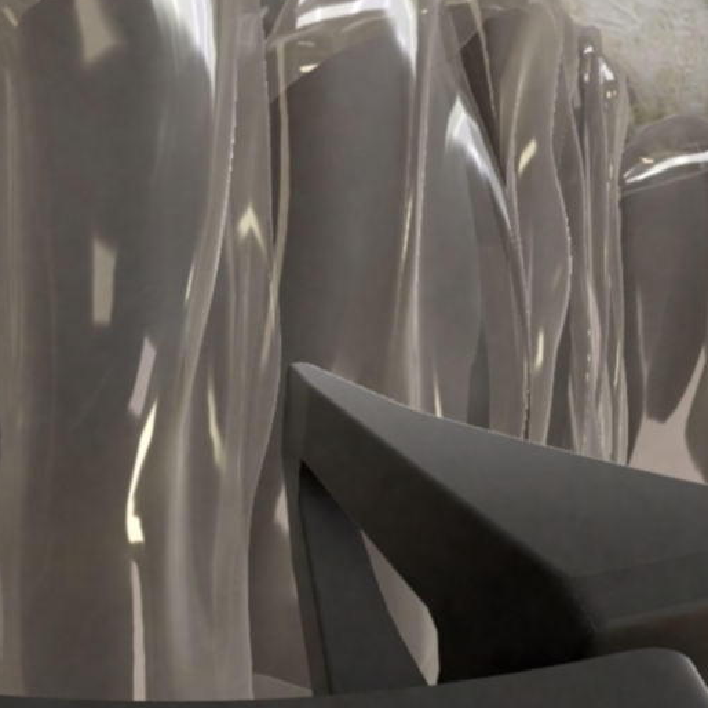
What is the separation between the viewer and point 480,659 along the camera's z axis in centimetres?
5.0

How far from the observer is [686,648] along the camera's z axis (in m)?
0.040

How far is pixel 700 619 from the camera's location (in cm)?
3.9

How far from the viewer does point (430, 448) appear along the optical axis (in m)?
0.067

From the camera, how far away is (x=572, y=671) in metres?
0.036
